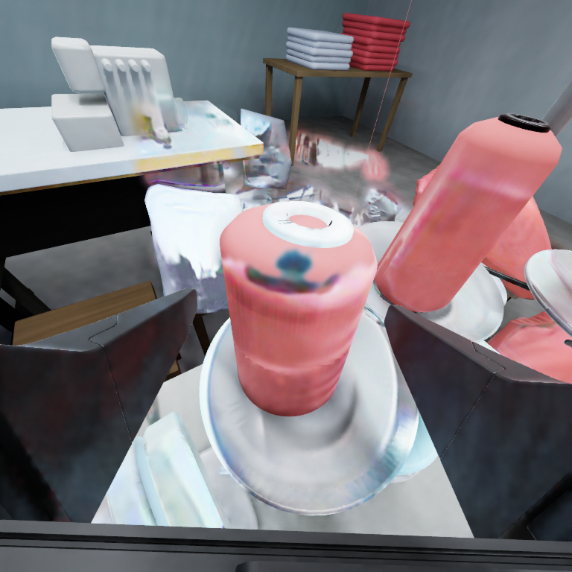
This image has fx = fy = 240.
I need the width of the pink thread cone at pixel [439, 226]. 5.6 centimeters
Find the distance between the pink thread cone at pixel [439, 226] and the camera. 15.4 centimeters
